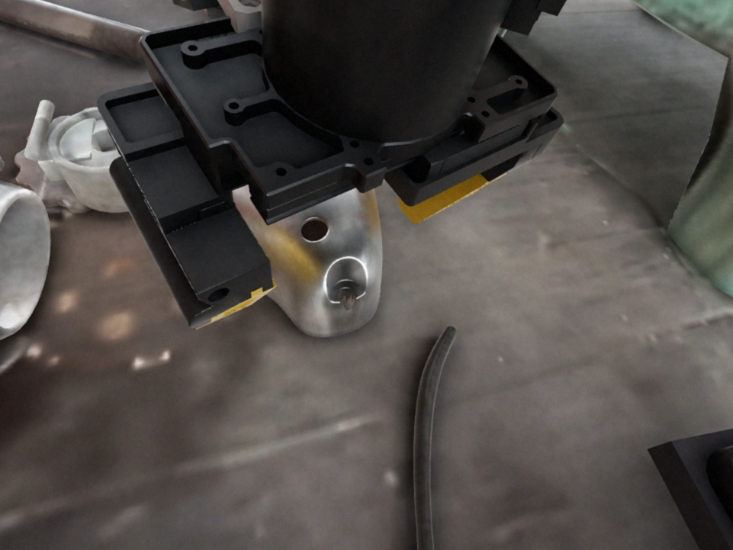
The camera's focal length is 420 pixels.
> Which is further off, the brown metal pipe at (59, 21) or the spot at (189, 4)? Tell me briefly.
The brown metal pipe at (59, 21), I'd say.
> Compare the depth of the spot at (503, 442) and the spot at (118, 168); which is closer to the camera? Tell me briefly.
Going with the spot at (118, 168).
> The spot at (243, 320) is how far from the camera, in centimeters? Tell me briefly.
The spot at (243, 320) sits about 19.0 centimetres away.
